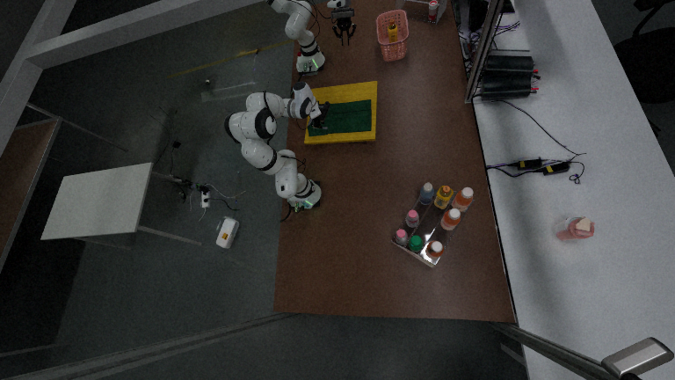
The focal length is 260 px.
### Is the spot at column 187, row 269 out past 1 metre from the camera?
yes

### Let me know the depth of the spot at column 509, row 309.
Maybe 1.17 metres.

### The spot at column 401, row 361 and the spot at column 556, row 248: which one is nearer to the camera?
I'd say the spot at column 556, row 248.

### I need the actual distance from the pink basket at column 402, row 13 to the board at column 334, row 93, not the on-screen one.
Roughly 0.68 metres.

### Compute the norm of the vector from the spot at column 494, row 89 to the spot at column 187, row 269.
Straight line: 2.90 metres.

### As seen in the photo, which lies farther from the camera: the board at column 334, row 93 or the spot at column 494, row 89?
I think the board at column 334, row 93.

